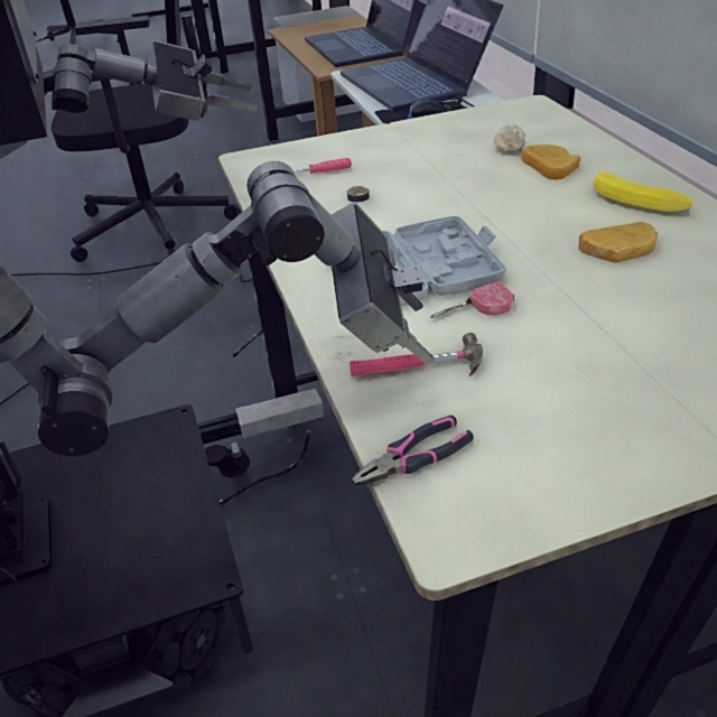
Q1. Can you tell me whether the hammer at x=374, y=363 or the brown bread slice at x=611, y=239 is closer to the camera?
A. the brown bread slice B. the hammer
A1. B.

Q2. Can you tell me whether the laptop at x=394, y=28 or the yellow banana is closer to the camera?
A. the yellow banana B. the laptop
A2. A.

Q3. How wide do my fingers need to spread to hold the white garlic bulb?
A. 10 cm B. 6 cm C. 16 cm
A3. B.

